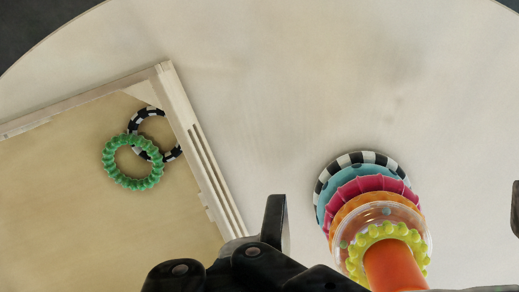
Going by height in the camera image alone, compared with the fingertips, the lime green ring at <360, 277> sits lower.
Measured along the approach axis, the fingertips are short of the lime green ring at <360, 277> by 12.7cm.
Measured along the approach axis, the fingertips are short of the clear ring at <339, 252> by 13.7cm.
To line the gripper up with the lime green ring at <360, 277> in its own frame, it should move 0.9cm to the right and 12.8cm down.
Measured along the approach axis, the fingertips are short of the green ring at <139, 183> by 24.1cm.
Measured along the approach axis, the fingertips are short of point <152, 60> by 25.9cm.
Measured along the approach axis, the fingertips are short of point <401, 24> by 26.5cm.
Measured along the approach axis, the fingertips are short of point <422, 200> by 26.4cm.
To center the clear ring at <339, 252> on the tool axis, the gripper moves 0.7cm to the left and 11.2cm down.
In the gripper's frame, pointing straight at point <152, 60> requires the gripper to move up.
